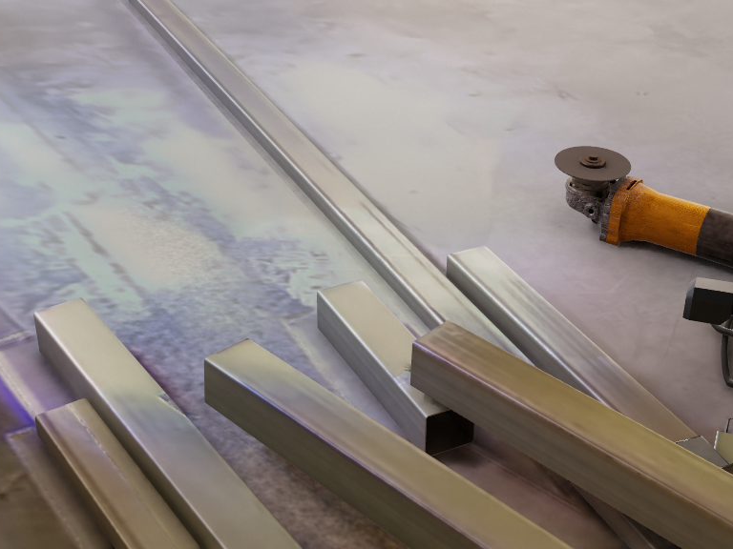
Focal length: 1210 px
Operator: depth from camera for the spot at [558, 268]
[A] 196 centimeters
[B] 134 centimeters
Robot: [B]
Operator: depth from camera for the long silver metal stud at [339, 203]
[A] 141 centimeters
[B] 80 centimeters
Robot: [A]
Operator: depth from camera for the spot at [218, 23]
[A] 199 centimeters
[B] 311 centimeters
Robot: [A]
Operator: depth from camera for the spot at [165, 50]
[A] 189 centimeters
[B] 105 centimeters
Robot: [A]
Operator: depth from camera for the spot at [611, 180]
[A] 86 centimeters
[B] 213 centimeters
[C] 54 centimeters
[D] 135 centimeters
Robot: [D]
